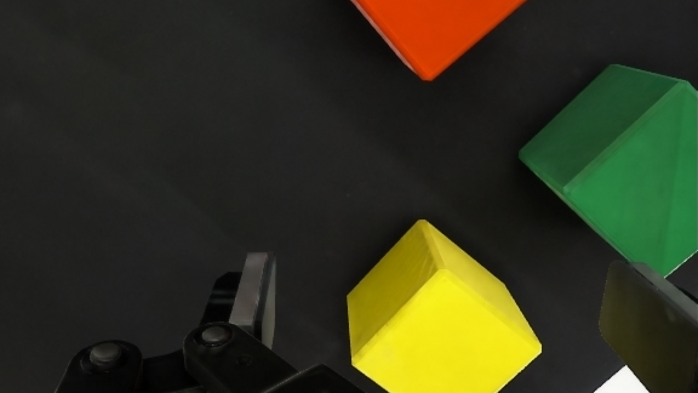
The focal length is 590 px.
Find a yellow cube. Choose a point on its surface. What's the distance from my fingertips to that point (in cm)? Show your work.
Where the fingertips would meet: at (429, 266), depth: about 16.5 cm
Yellow cube: at (434, 339), depth: about 20.7 cm
Ahead = object depth - fingertip depth = 20.7 - 16.5 = 4.2 cm
Right of the fingertips: about 1.0 cm
Down from the fingertips: about 3.2 cm
Total distance = sqrt(ahead^2 + right^2 + down^2) = sqrt(4.2^2 + 1.0^2 + 3.2^2) = 5.4 cm
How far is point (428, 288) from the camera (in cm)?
20.2
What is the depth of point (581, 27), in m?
0.223
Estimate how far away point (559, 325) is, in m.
0.261
